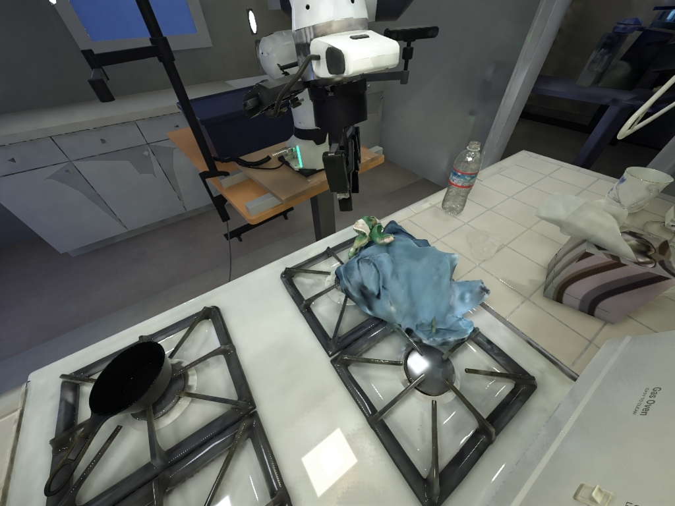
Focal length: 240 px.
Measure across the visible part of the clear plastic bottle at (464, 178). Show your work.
Real size ≈ 6.2 cm
Endpoints: (450, 173), (474, 182)
Apparent size = sqrt((474 - 450)^2 + (182 - 173)^2) = 26 px
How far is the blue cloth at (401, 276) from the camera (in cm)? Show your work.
Real size ≈ 22.9 cm
Endpoints: (358, 251), (463, 313)
Apparent size = sqrt((463 - 358)^2 + (313 - 251)^2) = 122 px
Distance from the camera = focal length * real size / apparent size = 240 * 22.9 / 122 = 45.0 cm
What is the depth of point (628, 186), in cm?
63.7
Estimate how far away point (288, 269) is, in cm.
54.3
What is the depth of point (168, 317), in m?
0.498
